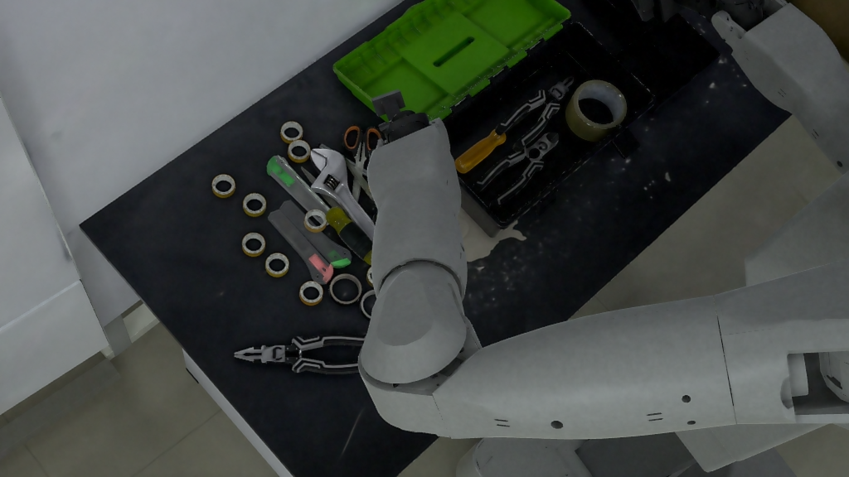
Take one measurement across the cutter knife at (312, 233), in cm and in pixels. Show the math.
Real size ≈ 13.0 cm
Edge pixels: (281, 206), (341, 259)
Size in pixels = √((341 − 281)² + (259 − 206)²) = 80 px
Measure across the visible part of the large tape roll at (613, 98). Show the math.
Real size ≈ 10.5 cm
Edge pixels: (580, 137), (612, 84)
Size in pixels = √((612 − 580)² + (137 − 84)²) = 62 px
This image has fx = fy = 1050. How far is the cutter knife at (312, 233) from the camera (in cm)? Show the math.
Distance = focal length × real size / size in pixels = 1050 × 13.0 / 80 = 170.6 cm
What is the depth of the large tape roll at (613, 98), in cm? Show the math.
Distance = focal length × real size / size in pixels = 1050 × 10.5 / 62 = 177.8 cm
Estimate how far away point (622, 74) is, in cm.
177.3
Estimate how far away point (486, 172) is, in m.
1.711
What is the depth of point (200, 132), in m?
1.659
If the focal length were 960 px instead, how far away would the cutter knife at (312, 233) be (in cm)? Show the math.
Distance = focal length × real size / size in pixels = 960 × 13.0 / 80 = 156.0 cm
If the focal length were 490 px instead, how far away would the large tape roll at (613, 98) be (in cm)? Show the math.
Distance = focal length × real size / size in pixels = 490 × 10.5 / 62 = 83.0 cm
